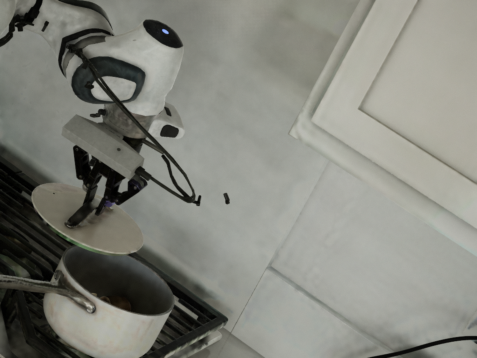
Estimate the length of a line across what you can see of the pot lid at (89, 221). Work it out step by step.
Actual size ≈ 20.1 cm
Endpoints: (32, 192), (141, 247)
Size in pixels = √((141 − 32)² + (247 − 192)²) = 122 px
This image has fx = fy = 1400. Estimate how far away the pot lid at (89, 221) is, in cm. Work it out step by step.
Depth = focal length × actual size / size in pixels = 1400 × 20.1 / 122 = 230.7 cm
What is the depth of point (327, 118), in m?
2.22
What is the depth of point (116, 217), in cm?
237.4
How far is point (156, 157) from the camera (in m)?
2.70
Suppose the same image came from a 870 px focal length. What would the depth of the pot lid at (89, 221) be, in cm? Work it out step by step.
Depth = focal length × actual size / size in pixels = 870 × 20.1 / 122 = 143.3 cm
